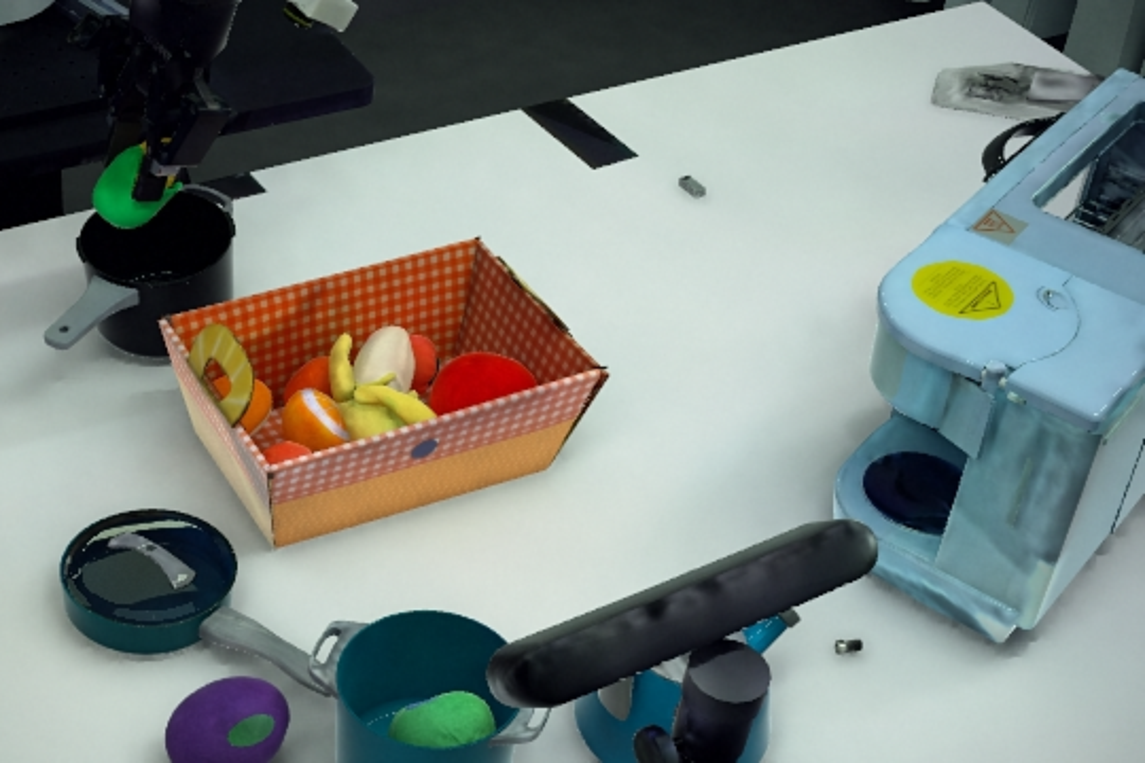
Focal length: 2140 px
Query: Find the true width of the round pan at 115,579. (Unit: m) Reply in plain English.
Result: The breadth of the round pan at 115,579 is about 0.11 m.
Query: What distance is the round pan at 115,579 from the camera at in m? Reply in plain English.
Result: The estimated depth of the round pan at 115,579 from the camera is 1.37 m.
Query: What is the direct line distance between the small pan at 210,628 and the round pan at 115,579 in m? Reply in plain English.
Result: The vector from the small pan at 210,628 to the round pan at 115,579 has a length of 0.07 m.
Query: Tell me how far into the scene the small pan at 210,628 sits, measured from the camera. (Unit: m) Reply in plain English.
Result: The small pan at 210,628 appears at a camera distance of 1.36 m.
